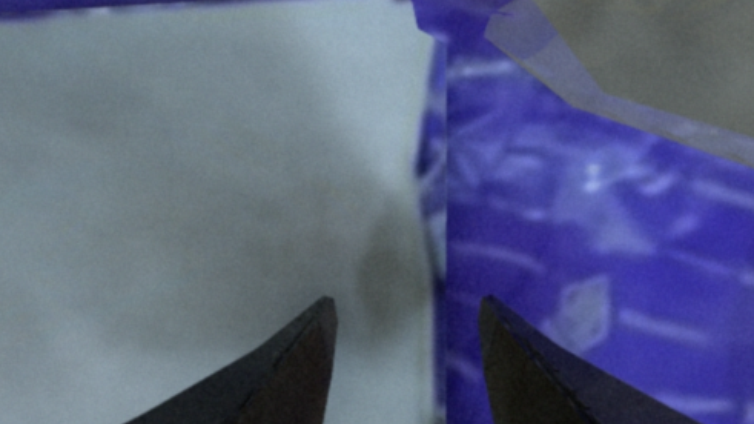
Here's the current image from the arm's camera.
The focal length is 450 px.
Question: Left/right offset of the point at x=552, y=94 with respect to the end effector, in cm?
Answer: right: 4.6 cm

Question: how far do the fingers have to go forward to get to the point at x=552, y=94
Use cm.
Answer: 5.5 cm

